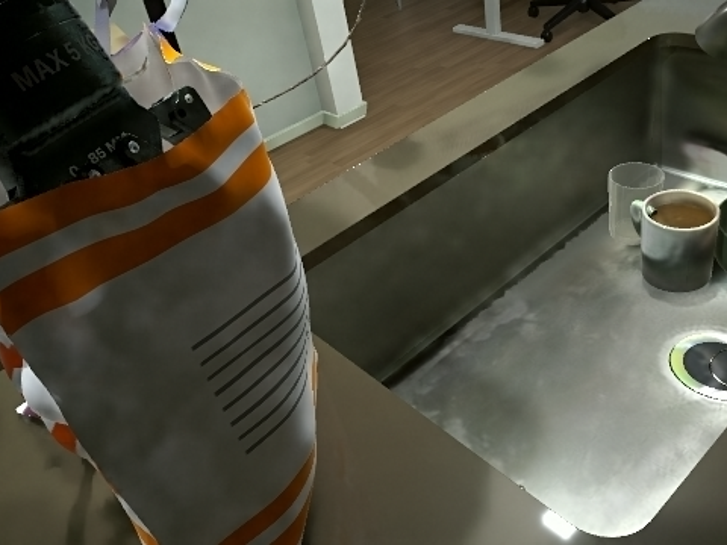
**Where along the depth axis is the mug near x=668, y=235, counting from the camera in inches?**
30.4

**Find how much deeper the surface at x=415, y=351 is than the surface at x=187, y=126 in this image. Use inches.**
18.7

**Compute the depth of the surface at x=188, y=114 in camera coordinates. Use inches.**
13.6

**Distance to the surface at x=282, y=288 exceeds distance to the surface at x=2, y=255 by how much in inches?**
3.7

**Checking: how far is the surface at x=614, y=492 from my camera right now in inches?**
24.5

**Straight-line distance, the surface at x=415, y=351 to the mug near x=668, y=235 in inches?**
13.3

